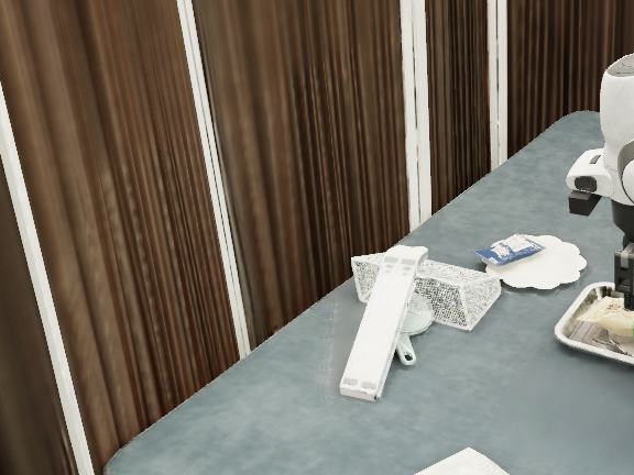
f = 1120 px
The blue snack bag located at (512, 245) sits 182 cm from the camera.
The depth at point (525, 18) is 241 cm.
The z-distance from the camera to the long white bar located at (383, 339) is 159 cm.
